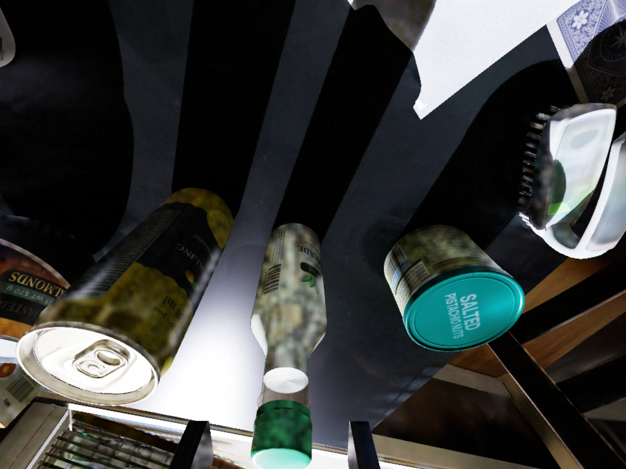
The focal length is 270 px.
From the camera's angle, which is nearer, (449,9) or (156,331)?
(156,331)

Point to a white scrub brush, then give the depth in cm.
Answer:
(568, 135), 18.0 cm

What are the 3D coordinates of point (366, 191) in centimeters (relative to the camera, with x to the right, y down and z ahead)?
(4.4, -3.6, 22.4)

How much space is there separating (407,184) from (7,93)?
29.9 cm

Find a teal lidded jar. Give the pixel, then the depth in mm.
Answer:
(410, 258), 224 mm

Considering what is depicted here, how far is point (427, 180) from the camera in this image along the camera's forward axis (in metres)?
0.221

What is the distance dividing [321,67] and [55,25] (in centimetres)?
16.8

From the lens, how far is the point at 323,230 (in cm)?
24.2

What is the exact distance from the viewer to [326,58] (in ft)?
0.576

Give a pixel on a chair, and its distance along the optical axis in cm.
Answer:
(606,381), 46.4 cm

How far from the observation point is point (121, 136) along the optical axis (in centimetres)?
19.5

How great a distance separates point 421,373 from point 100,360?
36.7 centimetres

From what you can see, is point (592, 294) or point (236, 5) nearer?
point (236, 5)

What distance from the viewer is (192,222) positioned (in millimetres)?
169

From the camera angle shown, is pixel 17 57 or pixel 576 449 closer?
pixel 17 57

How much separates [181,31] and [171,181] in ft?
0.337

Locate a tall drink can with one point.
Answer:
(115,325)

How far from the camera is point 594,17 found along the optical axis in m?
0.170

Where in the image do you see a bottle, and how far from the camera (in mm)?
[299,319], 149 mm

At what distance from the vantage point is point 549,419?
18.77 inches

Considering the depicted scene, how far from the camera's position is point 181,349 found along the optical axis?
1.053ft

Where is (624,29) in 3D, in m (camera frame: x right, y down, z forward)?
(0.193, -0.128, 0.173)
